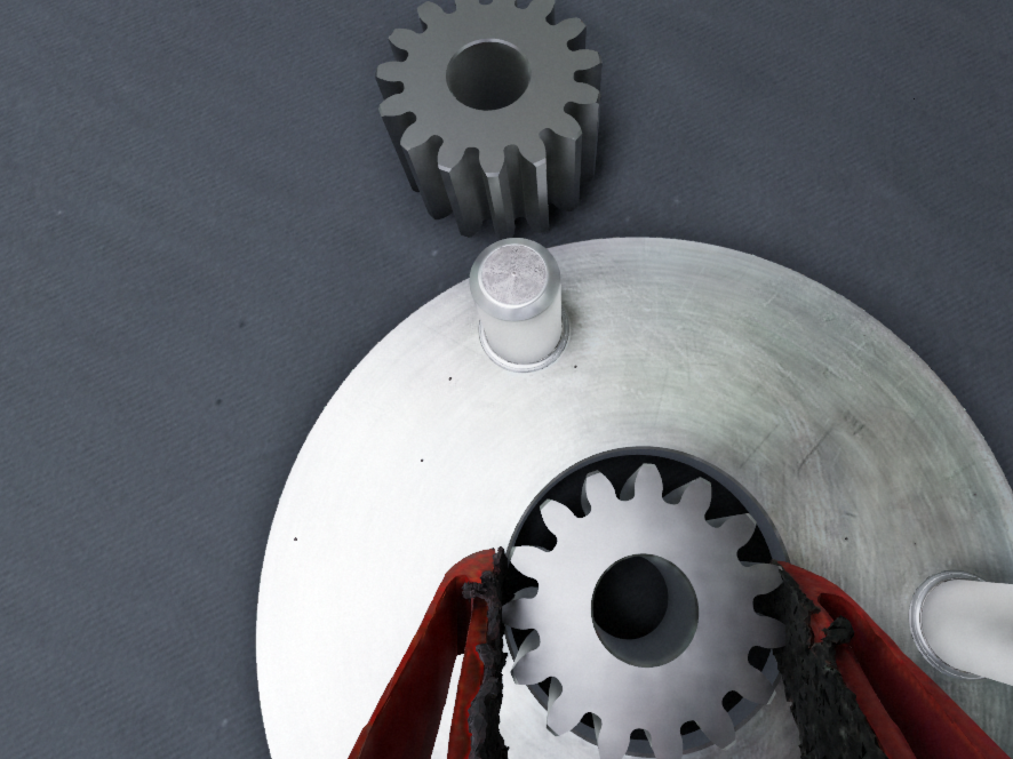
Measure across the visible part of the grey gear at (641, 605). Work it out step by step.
Real span ~ 3.8 cm
Edge pixels: (633, 473), (651, 746)
Span in the image = sqrt((651 - 633)**2 + (746 - 473)**2) = 274 px
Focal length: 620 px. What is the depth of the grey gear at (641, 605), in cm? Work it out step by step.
Depth = focal length * real span / span in the image = 620 * 3.8 / 274 = 8.6 cm
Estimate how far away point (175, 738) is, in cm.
11.1
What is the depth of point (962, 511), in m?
0.111
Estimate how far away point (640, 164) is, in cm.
13.9
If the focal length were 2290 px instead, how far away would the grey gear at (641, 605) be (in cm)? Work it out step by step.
Depth = focal length * real span / span in the image = 2290 * 3.8 / 274 = 31.8 cm
